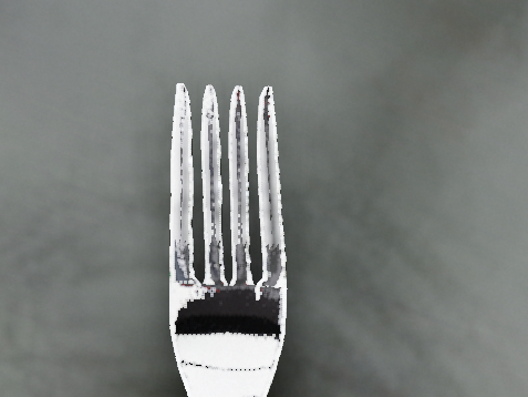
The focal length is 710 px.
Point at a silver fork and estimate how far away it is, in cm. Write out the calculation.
Position in the image: (218, 363)
Endpoints: (174, 347), (282, 347)
Span in pixels = 282 - 174 = 108 px
Physical span: about 2.1 cm
Distance from the camera = focal length * physical span / span in pixels = 710 * 2.1 / 108 = 13.8 cm
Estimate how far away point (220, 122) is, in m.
0.173
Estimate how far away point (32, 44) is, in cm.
17.4
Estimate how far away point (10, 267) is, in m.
0.171
